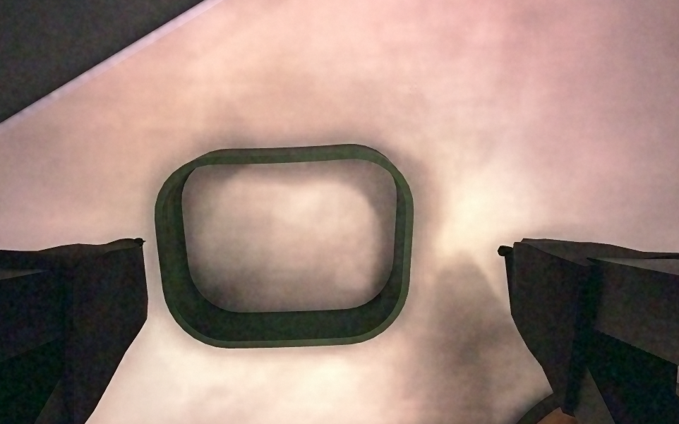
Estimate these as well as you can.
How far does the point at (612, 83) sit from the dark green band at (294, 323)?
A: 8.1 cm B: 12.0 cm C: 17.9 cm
A: 8.1 cm
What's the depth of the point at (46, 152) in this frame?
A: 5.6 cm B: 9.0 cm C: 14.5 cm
C: 14.5 cm
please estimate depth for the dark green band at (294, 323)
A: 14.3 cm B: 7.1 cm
A: 14.3 cm
